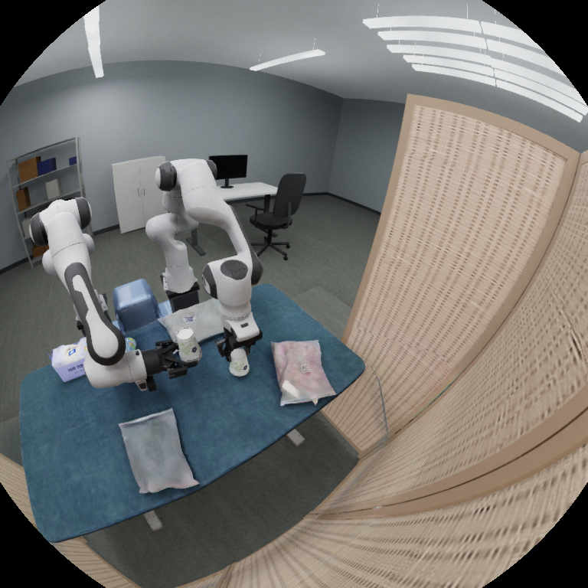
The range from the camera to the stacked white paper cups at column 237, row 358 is 29.4 inches.
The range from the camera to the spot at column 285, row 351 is 34.5 inches.
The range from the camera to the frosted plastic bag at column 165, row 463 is 18.3 inches.
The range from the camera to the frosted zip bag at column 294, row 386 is 29.4 inches.
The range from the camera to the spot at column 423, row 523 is 7.5 inches.
